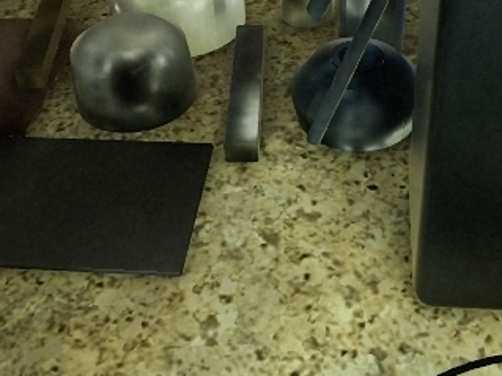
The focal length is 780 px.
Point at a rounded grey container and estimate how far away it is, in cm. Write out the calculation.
Pixel: (147, 58)
Endpoints: (123, 12), (143, 131)
Apparent size = sqrt((143 - 123)**2 + (131 - 12)**2) = 121 px
Actual size ~ 11.9 cm
Depth = focal length * actual size / apparent size = 780 * 11.9 / 121 = 76.7 cm
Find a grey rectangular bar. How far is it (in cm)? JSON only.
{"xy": [247, 98], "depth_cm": 72.7}
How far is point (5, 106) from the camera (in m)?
0.735
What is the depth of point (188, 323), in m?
0.559
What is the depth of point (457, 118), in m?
0.446
